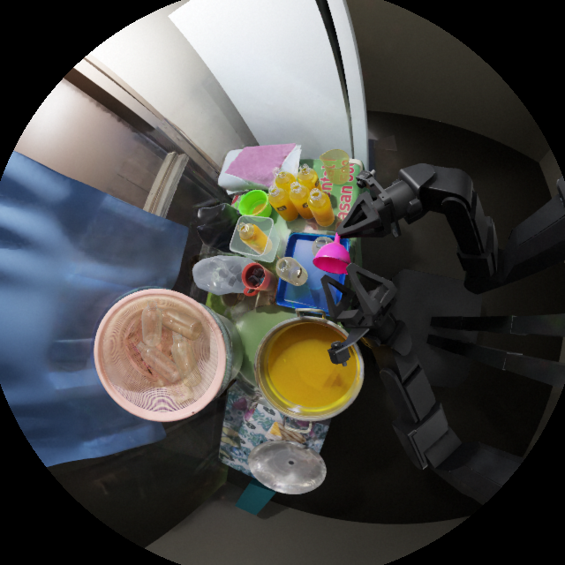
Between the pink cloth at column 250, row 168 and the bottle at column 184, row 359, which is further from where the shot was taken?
The pink cloth
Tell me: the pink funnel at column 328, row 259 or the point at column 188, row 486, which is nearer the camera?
The pink funnel at column 328, row 259
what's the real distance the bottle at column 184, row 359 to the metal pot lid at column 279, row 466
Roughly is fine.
50 centimetres
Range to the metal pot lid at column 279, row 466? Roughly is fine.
52 centimetres
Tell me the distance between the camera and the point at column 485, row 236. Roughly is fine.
25 centimetres
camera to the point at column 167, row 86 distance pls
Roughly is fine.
43 centimetres
